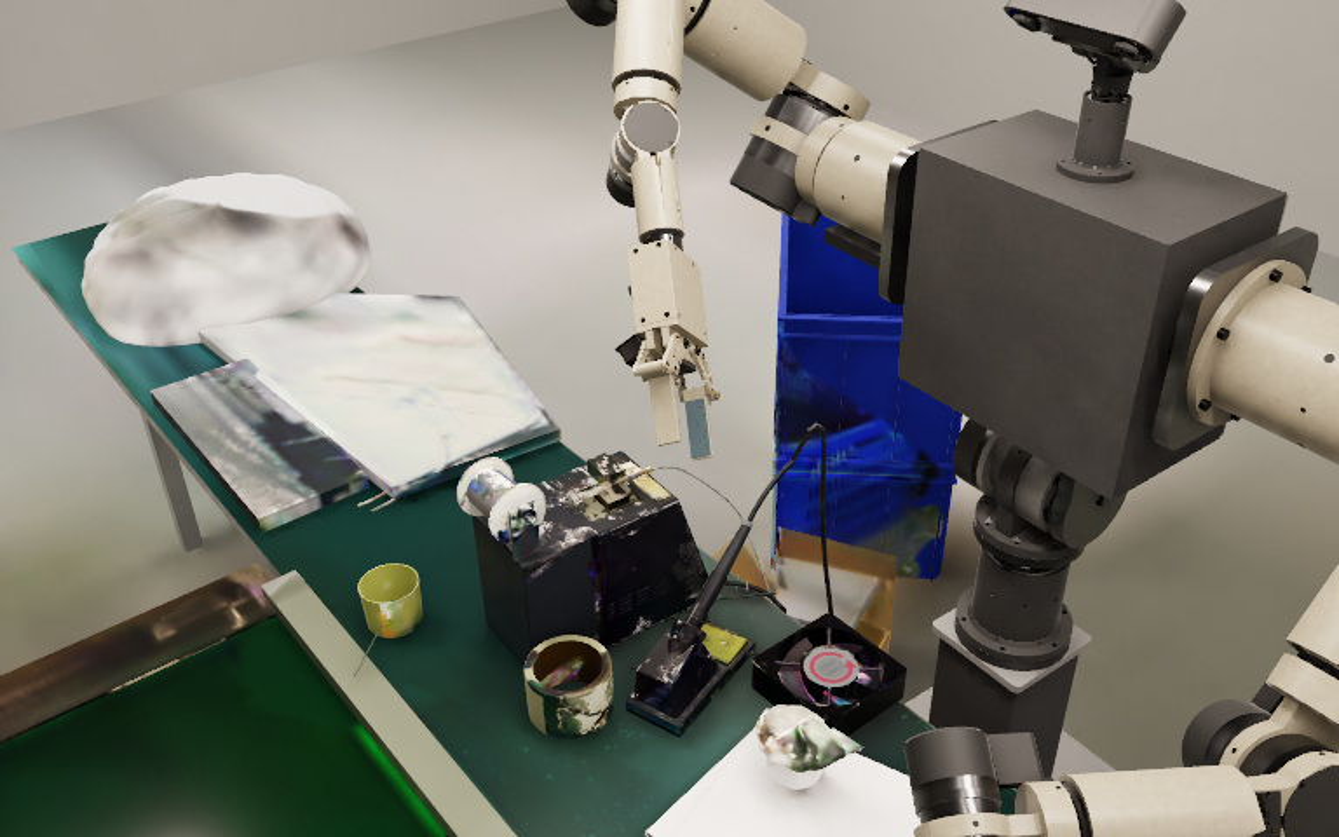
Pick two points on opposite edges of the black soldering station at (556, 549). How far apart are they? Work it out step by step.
Real size ≈ 23.6 cm
Opposite edges: (479, 568), (686, 519)
Apparent size = √((686 − 479)² + (568 − 519)²) = 213 px
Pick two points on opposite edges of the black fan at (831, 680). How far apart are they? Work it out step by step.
Real size ≈ 13.0 cm
Opposite edges: (778, 641), (878, 714)
Apparent size = √((878 − 778)² + (714 − 641)²) = 124 px
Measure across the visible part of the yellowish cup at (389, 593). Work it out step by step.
Real size ≈ 8.6 cm
Opposite edges: (385, 565), (397, 636)
Apparent size = √((397 − 385)² + (636 − 565)²) = 72 px
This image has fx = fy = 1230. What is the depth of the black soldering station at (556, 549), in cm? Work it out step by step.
Depth = focal length × real size / apparent size = 1230 × 23.6 / 213 = 136.3 cm
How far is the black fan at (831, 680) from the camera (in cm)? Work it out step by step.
Depth = focal length × real size / apparent size = 1230 × 13.0 / 124 = 129.0 cm
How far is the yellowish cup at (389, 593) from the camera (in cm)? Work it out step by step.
Depth = focal length × real size / apparent size = 1230 × 8.6 / 72 = 146.9 cm
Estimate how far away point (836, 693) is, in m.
1.291
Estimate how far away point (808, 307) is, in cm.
284.0
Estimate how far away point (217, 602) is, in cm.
148.8
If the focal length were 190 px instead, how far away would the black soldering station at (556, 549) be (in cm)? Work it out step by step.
Depth = focal length × real size / apparent size = 190 × 23.6 / 213 = 21.1 cm
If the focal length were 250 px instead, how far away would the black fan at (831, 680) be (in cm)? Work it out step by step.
Depth = focal length × real size / apparent size = 250 × 13.0 / 124 = 26.2 cm
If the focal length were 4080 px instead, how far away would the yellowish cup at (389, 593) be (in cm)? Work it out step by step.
Depth = focal length × real size / apparent size = 4080 × 8.6 / 72 = 487.3 cm
